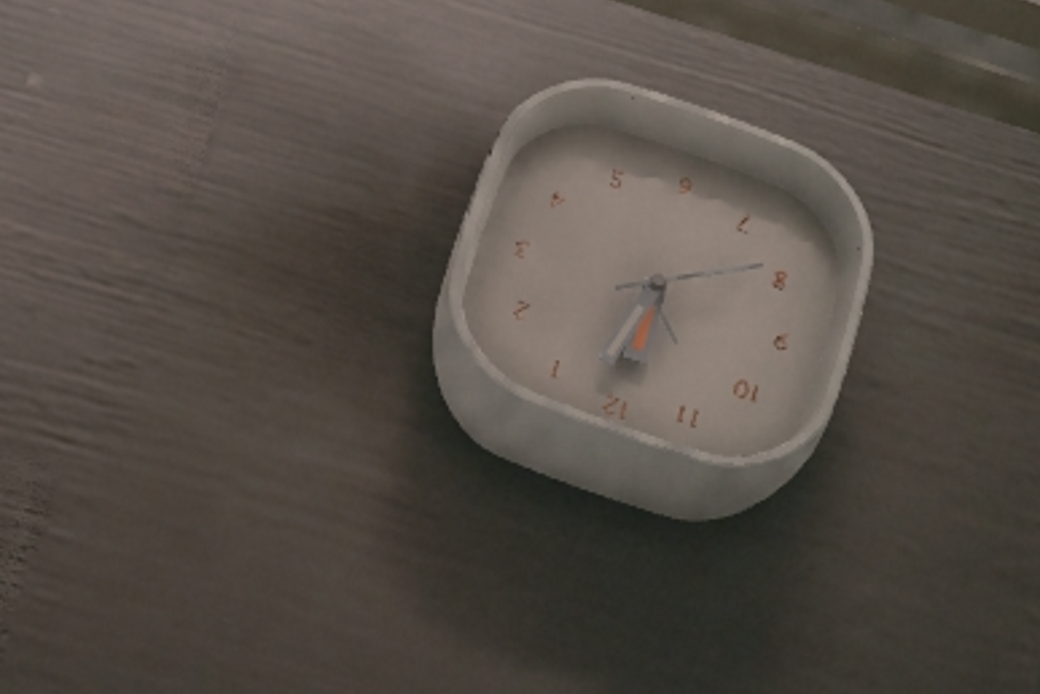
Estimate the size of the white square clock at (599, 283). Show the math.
Real size ≈ 9.6 cm
Edge pixels: (457, 236), (845, 366)
Size in the image = √((845 − 457)² + (366 − 236)²) = 409 px
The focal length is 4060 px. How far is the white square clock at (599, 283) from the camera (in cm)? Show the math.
Distance from the camera = focal length × real size ÷ size in the image = 4060 × 9.6 ÷ 409 = 95.3 cm
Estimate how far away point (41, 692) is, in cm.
92.5
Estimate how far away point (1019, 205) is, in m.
1.035
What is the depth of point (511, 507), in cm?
96.7
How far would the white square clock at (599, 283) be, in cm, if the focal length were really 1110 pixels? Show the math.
Distance from the camera = focal length × real size ÷ size in the image = 1110 × 9.6 ÷ 409 = 26.1 cm
